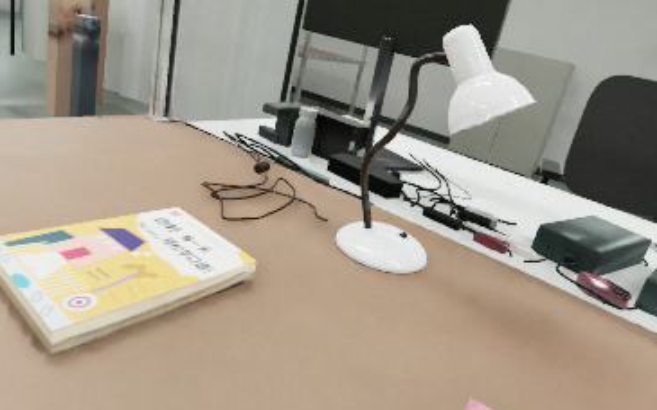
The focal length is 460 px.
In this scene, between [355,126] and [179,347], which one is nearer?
[179,347]

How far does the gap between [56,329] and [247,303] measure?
190 mm

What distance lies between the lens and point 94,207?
662 millimetres

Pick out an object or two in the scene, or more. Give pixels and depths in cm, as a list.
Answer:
- desk lamp [472,99]: 54.3 cm
- water bottle [303,148]: 109.6 cm

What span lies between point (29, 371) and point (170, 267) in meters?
0.159

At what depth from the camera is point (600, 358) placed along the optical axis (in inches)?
22.78

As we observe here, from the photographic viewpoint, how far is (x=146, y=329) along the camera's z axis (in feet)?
1.511

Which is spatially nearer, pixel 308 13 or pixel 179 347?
pixel 179 347

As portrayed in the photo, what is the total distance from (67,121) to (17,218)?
0.485 meters

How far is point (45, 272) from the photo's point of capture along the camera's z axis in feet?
1.524

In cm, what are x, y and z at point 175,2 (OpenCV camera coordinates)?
(-35.7, -47.4, 105.6)

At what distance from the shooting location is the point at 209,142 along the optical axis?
3.486 ft

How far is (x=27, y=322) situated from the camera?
0.433 metres

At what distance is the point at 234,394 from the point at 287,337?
94 mm

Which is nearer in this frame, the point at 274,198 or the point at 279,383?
the point at 279,383

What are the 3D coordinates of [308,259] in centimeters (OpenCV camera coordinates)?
(-2.7, 7.5, 64.8)

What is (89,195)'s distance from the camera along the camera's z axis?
694mm

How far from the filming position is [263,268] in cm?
60.7
